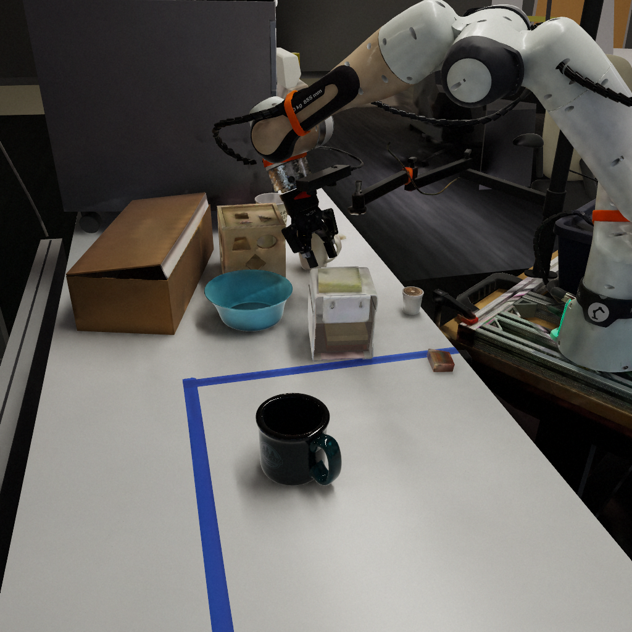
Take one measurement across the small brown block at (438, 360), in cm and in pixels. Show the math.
Physical size: about 4.6 cm
Opposite edges: (428, 360), (452, 360)
Size in the image = 452 - 428 = 24 px
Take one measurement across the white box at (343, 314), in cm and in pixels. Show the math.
Physical size: about 13.0 cm
Opposite edges: (308, 314), (375, 314)
Size in the image = 375 - 308 = 67 px
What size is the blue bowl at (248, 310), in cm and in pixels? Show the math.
Physical size: about 15.3 cm
Opposite edges: (208, 300), (286, 300)
Size in the image = 286 - 208 = 78 px
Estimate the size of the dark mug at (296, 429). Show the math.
Physical size: about 13.1 cm
Opposite edges: (293, 393), (303, 484)
Size in the image = sqrt((303 - 293)^2 + (484 - 393)^2) = 92 px
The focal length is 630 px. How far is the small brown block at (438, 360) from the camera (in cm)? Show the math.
Distance from the camera = focal length * physical size / size in the image = 630 * 4.6 / 24 = 120.8 cm
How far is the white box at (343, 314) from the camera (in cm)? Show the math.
Distance from the camera = focal length * physical size / size in the image = 630 * 13.0 / 67 = 122.2 cm
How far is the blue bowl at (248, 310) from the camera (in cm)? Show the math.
Distance from the camera = focal length * physical size / size in the image = 630 * 15.3 / 78 = 123.6 cm
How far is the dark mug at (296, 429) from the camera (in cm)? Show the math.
Distance from the camera = focal length * physical size / size in the image = 630 * 13.1 / 92 = 89.7 cm
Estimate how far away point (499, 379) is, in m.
1.28
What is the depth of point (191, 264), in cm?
136.5
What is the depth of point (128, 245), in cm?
127.8
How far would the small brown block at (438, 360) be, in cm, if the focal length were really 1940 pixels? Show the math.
Distance from the camera = focal length * physical size / size in the image = 1940 * 4.6 / 24 = 371.8 cm
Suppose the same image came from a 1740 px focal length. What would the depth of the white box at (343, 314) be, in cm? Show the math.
Distance from the camera = focal length * physical size / size in the image = 1740 * 13.0 / 67 = 337.6 cm
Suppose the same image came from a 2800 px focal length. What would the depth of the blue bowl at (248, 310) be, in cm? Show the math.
Distance from the camera = focal length * physical size / size in the image = 2800 * 15.3 / 78 = 549.2 cm
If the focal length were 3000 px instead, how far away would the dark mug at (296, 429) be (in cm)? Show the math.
Distance from the camera = focal length * physical size / size in the image = 3000 * 13.1 / 92 = 427.2 cm
